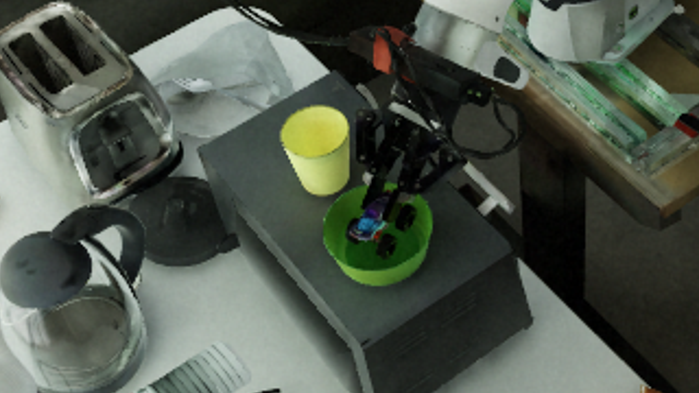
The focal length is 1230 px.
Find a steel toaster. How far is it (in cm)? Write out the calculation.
Position in the image: (55, 114)
Opposite edges: (21, 17), (138, 192)
Size in the image = √((138 - 21)² + (192 - 17)²) = 211 px
True size ≈ 28.8 cm
Distance = focal length · true size / size in the image = 1230 · 28.8 / 211 = 167.9 cm
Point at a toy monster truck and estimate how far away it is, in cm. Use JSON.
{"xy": [370, 217], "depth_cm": 130.1}
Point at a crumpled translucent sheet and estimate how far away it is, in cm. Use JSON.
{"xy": [219, 60], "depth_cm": 182.0}
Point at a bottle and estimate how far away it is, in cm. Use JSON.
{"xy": [221, 365], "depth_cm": 143.3}
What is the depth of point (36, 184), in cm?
172.9
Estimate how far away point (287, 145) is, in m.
1.38
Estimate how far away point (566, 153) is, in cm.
186.7
